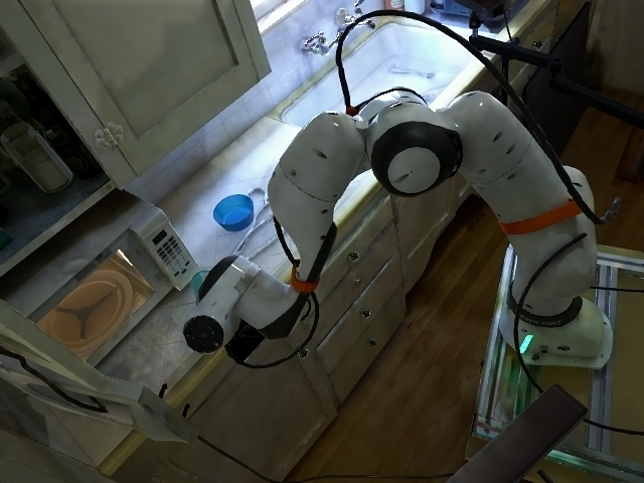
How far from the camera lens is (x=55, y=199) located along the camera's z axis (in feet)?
3.367

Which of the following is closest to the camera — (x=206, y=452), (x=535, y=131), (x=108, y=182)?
(x=535, y=131)

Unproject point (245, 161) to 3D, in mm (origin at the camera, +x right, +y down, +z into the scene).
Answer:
(-253, -263, 1564)

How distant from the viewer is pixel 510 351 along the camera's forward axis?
1.080 meters

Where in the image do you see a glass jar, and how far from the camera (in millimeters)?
(18, 148), 952 millimeters

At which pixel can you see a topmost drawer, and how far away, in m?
(377,217), 1.477 m

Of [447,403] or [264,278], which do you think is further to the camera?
[447,403]

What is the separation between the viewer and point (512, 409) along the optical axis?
100.6 centimetres

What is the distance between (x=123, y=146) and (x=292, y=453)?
1.246m

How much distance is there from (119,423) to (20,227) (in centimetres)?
45.8

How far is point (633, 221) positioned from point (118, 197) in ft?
7.124

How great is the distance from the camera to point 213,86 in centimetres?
111.0

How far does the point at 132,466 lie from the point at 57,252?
1.669 ft

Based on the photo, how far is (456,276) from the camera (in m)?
2.174

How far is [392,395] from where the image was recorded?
1.887 meters

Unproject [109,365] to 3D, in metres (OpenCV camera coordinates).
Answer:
(-0.519, 0.303, 1.159)

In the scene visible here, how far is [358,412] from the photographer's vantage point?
1873 millimetres

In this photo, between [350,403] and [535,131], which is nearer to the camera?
[535,131]

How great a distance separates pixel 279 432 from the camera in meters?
1.564
